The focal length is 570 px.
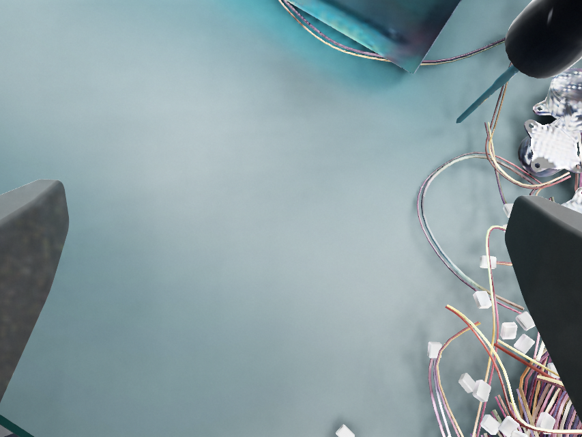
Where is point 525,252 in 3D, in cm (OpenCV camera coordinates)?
(4.3, 0.6, 10.7)

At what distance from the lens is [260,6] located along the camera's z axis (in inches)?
12.18

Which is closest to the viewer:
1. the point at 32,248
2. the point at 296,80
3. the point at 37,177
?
the point at 32,248

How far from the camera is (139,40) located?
298mm

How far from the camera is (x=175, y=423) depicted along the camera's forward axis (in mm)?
258

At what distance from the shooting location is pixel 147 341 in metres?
0.27

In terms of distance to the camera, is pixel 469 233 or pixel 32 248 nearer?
pixel 32 248

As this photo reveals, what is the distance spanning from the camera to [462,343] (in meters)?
0.28

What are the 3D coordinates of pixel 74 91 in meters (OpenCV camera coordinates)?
(-0.111, -0.065, 0.289)

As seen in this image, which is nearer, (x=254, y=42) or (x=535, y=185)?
(x=535, y=185)

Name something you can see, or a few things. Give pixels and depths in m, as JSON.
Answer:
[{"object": "motor", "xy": [551, 153], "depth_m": 0.289}]

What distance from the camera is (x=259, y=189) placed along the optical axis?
286mm

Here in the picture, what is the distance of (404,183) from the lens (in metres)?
0.29

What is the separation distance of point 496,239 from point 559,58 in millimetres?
112

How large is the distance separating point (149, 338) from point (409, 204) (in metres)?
0.14

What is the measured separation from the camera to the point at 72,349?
26.1 cm

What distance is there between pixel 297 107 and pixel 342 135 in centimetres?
2.8

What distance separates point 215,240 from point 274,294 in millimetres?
39
